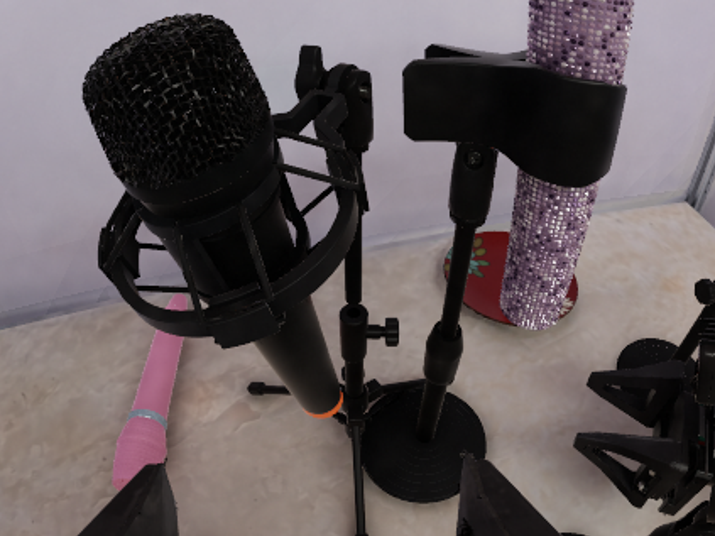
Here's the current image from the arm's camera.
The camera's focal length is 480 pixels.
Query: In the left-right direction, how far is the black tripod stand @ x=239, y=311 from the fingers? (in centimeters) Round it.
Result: 2 cm left
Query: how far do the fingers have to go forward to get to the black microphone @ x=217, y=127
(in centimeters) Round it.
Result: Approximately 6 cm
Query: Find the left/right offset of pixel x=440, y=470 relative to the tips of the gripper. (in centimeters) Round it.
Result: 10 cm right
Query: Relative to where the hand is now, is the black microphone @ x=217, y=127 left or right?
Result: Left
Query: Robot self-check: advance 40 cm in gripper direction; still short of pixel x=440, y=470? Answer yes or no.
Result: No
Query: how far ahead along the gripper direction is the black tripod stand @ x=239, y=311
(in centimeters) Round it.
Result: Approximately 5 cm
